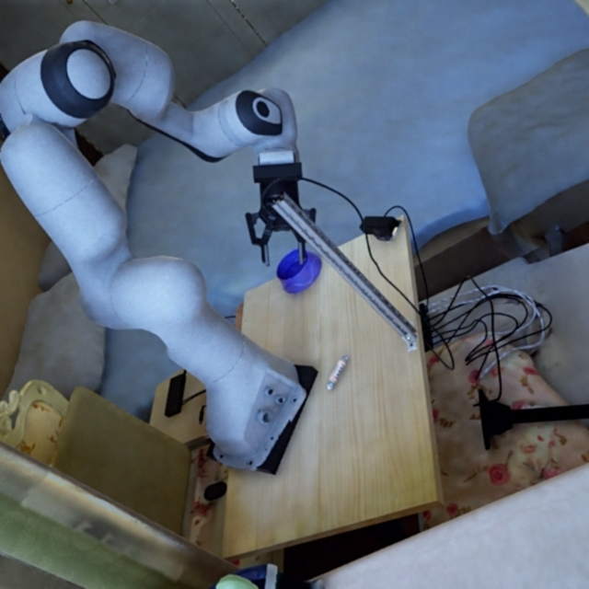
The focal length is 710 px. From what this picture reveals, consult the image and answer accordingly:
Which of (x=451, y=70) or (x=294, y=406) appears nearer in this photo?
(x=294, y=406)

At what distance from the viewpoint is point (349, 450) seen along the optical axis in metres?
1.146

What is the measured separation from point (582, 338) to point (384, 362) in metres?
0.423

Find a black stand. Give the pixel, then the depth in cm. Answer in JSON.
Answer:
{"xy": [506, 417], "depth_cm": 122.4}

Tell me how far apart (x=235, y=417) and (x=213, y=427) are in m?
0.056

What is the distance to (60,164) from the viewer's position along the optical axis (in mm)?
978

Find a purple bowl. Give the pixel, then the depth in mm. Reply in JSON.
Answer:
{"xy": [291, 272], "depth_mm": 1516}

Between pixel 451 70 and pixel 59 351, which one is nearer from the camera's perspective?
pixel 451 70

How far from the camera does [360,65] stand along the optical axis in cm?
239.5

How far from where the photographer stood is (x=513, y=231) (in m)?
1.699

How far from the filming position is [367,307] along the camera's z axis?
4.312ft

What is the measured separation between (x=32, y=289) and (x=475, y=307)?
2.006 meters

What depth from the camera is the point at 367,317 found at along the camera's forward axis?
130.0cm

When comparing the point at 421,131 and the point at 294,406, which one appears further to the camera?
the point at 421,131

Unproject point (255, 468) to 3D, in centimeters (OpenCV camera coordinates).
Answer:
(-6.8, 30.2, 122.4)

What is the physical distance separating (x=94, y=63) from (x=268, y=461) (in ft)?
2.259

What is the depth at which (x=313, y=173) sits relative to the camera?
7.180ft

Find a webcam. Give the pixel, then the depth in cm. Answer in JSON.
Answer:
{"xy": [390, 228], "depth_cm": 134.2}

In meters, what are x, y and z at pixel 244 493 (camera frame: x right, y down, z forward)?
(-0.088, 0.348, 1.234)

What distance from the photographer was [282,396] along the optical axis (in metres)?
1.253
